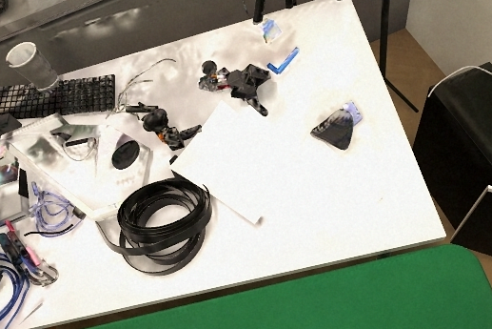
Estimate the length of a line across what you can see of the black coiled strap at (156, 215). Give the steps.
Real span ~ 21.5 cm
Edges: (136, 189), (191, 260)
Span in pixels = sqrt((191 - 136)**2 + (260 - 189)**2) = 90 px
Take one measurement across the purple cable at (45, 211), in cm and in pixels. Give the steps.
Real span ~ 9.8 cm
Edges: (36, 228), (55, 194)
Span in pixels = sqrt((55 - 36)**2 + (228 - 194)**2) = 39 px
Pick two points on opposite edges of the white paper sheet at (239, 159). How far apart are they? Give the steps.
Real span ~ 20.2 cm
Edges: (212, 194), (261, 132)
Span in pixels = sqrt((261 - 212)**2 + (194 - 132)**2) = 79 px
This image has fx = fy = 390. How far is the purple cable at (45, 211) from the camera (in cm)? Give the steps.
Distance from the camera = focal length * real span / span in pixels = 390 * 9.8 / 39 = 98.0 cm
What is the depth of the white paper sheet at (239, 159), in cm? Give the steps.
Distance from the camera = focal length * real span / span in pixels = 390 * 20.2 / 79 = 99.7 cm
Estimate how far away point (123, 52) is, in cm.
155.4
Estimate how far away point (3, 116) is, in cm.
111.2
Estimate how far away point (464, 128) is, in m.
1.183
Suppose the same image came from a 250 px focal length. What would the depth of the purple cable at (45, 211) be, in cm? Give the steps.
Distance from the camera = focal length * real span / span in pixels = 250 * 9.8 / 39 = 62.8 cm
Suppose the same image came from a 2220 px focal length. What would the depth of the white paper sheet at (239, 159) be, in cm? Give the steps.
Distance from the camera = focal length * real span / span in pixels = 2220 * 20.2 / 79 = 567.6 cm
